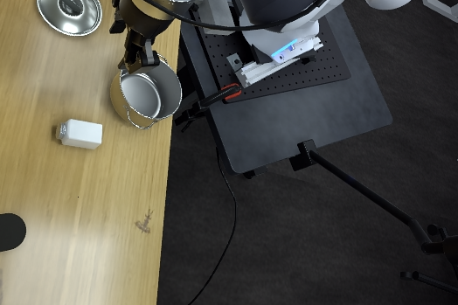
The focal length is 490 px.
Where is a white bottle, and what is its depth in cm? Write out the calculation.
Position in the image: (90, 135)
Opposite edges: (65, 131), (101, 137)
Size in pixels = sqrt((101 - 65)^2 + (137 - 131)^2) = 36 px
Real size: about 5.7 cm
Depth = focal length * real size / size in pixels = 490 * 5.7 / 36 = 77.6 cm
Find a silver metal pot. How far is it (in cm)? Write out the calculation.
Position in the image: (129, 94)
Opposite edges: (116, 110), (176, 75)
Size in pixels = sqrt((176 - 116)^2 + (110 - 75)^2) = 69 px
Real size: about 12.7 cm
Depth = focal length * real size / size in pixels = 490 * 12.7 / 69 = 90.2 cm
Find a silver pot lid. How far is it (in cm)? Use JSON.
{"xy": [85, 12], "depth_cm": 88.4}
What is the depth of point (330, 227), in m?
2.147
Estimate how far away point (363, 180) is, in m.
2.373
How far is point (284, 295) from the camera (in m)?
1.888
